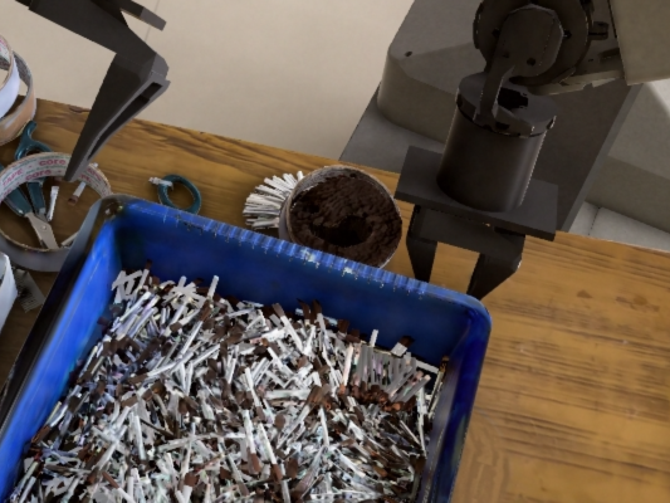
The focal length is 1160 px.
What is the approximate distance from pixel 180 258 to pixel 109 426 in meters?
0.131

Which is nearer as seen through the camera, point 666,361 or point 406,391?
point 406,391

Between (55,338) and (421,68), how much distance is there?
2.947ft

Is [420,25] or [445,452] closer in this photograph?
[445,452]

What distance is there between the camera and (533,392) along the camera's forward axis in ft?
2.552

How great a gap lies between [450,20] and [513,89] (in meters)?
0.822

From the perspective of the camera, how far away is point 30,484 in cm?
66.4

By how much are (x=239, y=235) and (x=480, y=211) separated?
152 millimetres

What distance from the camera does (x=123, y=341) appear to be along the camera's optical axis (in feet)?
2.375

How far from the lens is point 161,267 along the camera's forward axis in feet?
2.538

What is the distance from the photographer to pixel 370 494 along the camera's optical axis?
0.676m

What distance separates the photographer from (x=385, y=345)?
77.4 centimetres

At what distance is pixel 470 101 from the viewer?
0.694 metres

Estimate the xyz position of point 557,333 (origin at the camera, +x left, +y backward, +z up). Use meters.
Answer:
(-0.154, -0.804, -0.057)

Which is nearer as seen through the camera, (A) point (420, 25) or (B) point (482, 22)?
(B) point (482, 22)

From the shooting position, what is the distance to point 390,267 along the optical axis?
0.819 metres

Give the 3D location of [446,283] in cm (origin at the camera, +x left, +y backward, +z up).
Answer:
(-7.9, -81.6, -2.3)
